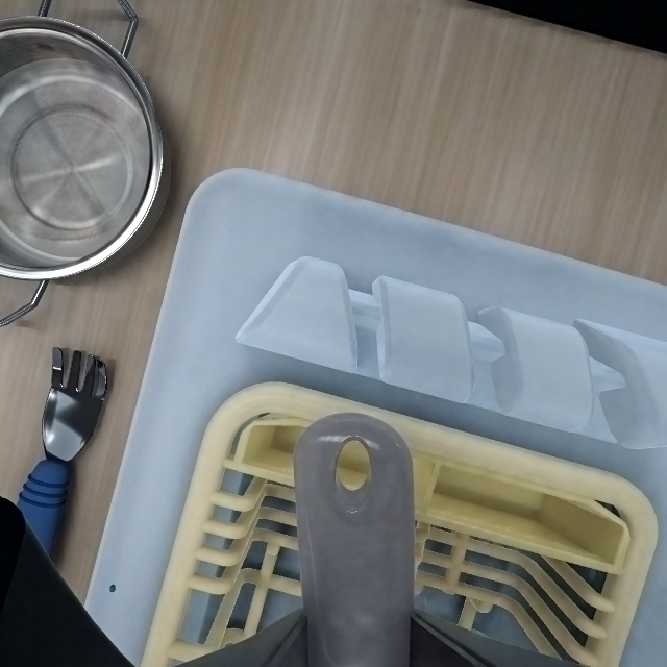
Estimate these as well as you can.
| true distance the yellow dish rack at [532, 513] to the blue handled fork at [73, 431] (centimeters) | 19 |
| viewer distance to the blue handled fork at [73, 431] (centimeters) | 23 |
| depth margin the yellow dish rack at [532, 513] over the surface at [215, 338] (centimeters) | 4 |
